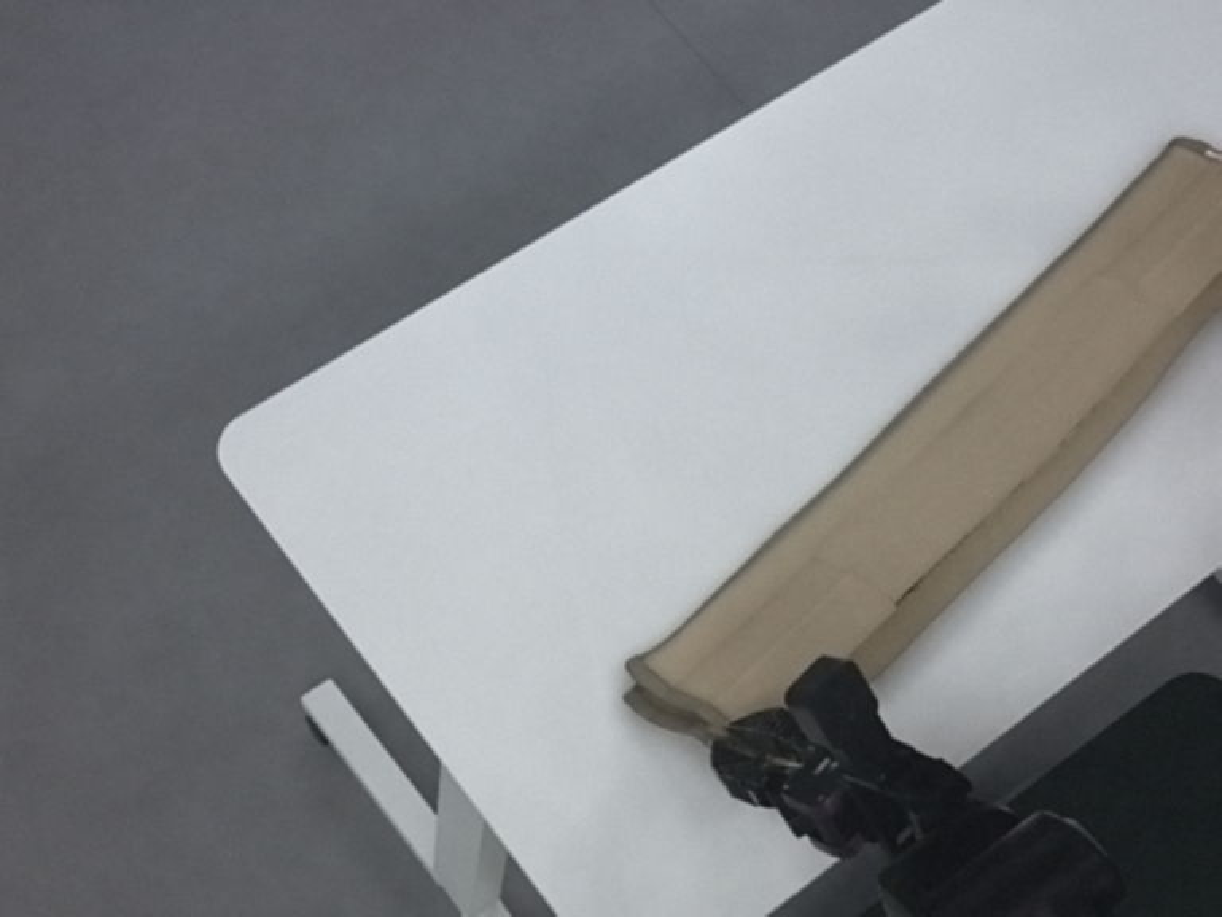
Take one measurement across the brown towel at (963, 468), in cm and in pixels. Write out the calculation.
Physical size ≈ 15.1 cm
Opposite edges: (905, 407), (1023, 531)
Size in pixels = sqrt((1023 - 905)^2 + (531 - 407)^2) = 171 px
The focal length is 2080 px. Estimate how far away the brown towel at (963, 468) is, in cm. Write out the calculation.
Distance from the camera = focal length * physical size / size in pixels = 2080 * 15.1 / 171 = 183.7 cm
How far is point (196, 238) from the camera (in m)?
2.792
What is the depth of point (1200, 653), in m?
2.618
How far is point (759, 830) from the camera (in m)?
1.648
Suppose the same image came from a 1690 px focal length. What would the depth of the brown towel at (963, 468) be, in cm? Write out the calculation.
Distance from the camera = focal length * physical size / size in pixels = 1690 * 15.1 / 171 = 149.2 cm
